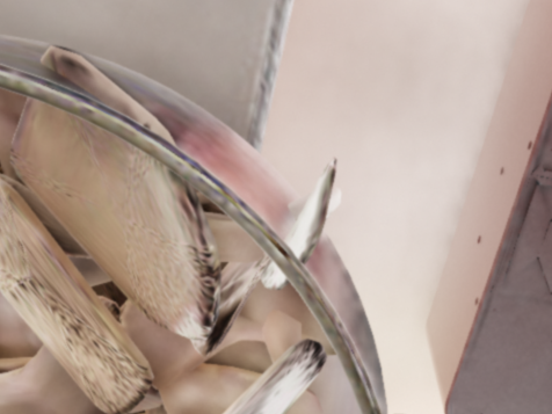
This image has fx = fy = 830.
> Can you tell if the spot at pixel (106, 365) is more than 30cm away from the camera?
No.
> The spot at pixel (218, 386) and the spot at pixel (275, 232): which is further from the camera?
The spot at pixel (218, 386) is the farther one.
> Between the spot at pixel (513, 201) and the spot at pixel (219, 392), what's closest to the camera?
That's the spot at pixel (219, 392).
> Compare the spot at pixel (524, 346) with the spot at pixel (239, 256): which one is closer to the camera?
It looks like the spot at pixel (239, 256) is nearer.
